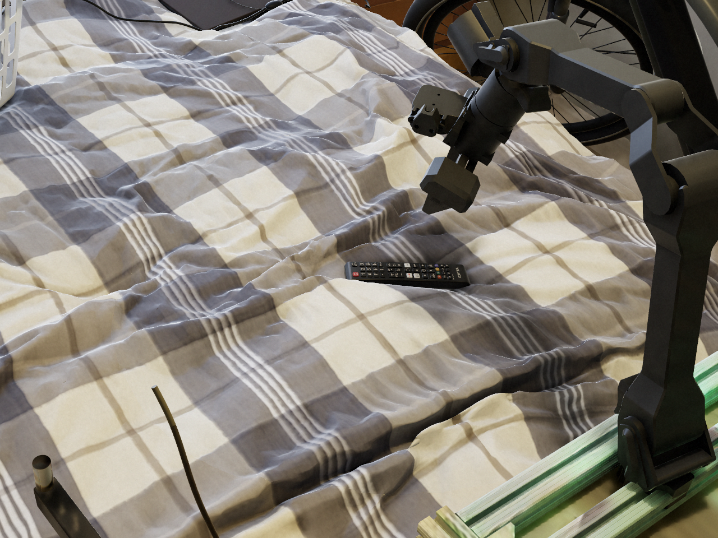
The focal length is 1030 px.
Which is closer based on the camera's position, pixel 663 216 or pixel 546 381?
pixel 663 216

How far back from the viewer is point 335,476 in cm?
112.7

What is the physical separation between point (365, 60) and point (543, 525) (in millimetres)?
956

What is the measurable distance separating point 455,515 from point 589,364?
14.51 inches

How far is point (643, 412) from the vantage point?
3.363 ft

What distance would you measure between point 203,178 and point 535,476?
0.698 m

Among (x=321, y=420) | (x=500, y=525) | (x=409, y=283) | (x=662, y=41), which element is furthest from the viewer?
(x=662, y=41)

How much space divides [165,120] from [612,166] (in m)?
0.719

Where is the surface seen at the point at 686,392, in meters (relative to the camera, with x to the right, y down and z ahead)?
(0.326, 0.123, 1.024)

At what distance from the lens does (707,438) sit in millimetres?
1058

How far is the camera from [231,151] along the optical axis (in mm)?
1566

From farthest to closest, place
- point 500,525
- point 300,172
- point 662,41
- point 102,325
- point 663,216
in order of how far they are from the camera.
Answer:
point 662,41
point 300,172
point 102,325
point 500,525
point 663,216

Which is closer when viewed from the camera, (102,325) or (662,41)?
(102,325)

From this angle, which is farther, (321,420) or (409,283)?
(409,283)

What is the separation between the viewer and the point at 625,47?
2767mm

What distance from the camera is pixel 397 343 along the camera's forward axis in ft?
4.162

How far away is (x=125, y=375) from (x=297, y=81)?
28.76 inches

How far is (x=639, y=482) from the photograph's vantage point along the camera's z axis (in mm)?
1044

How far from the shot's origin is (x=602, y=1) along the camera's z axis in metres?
2.308

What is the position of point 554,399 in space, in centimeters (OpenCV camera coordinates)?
(23.8, 15.9, 125.2)

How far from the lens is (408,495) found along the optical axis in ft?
3.715

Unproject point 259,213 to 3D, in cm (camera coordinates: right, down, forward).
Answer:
(-14.0, -7.8, 145.5)

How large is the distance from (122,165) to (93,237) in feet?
0.648
